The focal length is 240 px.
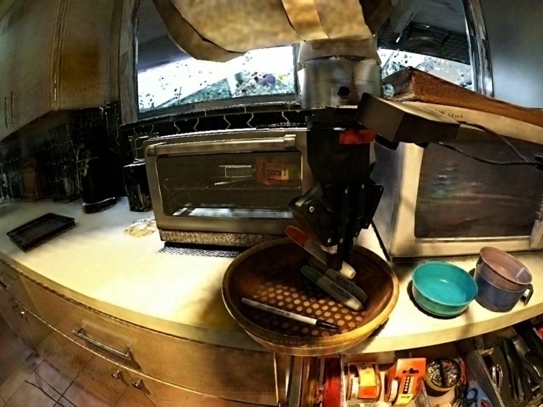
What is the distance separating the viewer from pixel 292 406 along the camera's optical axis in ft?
0.778

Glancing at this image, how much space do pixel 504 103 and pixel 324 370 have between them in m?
0.651

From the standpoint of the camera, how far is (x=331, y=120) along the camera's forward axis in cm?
20.2

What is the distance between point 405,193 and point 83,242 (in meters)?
0.810

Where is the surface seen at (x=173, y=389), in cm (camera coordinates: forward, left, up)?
(41.9, 23.1, -44.0)

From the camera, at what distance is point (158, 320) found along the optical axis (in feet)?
1.046

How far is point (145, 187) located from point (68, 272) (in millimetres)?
415

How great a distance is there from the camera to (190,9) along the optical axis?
12.6cm

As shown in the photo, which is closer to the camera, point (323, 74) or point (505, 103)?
point (323, 74)

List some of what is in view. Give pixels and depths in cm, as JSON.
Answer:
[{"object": "cup", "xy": [485, 289], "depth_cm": 25.5}, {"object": "black tray", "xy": [43, 227], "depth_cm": 65.9}, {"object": "teal bowl", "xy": [429, 282], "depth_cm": 34.1}]

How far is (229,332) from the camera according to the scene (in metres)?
0.298

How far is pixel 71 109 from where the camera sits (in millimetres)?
663

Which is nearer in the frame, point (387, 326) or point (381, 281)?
point (387, 326)

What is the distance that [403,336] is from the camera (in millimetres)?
261

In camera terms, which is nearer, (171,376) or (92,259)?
(171,376)

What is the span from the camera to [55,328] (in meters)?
0.475

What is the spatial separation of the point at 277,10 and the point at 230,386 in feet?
1.754

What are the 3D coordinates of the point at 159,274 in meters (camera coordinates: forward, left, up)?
(0.424, 0.219, -0.140)
